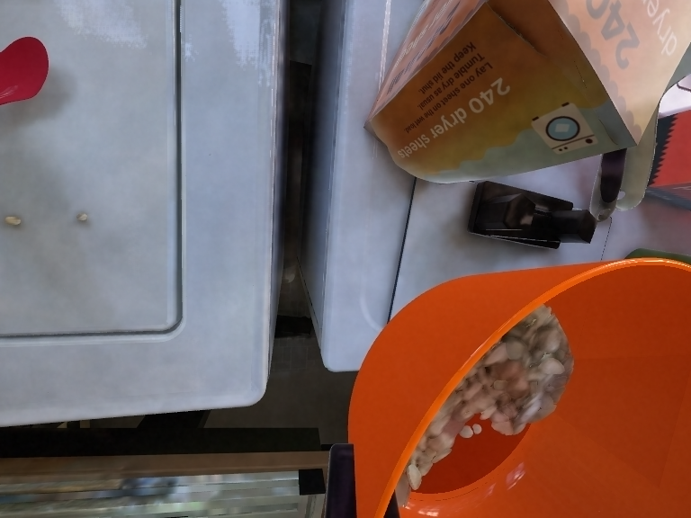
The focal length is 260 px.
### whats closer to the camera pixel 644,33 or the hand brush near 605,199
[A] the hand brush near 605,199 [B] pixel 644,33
B

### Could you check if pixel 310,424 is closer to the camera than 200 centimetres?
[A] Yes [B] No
A

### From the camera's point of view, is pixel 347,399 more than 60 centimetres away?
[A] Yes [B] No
A

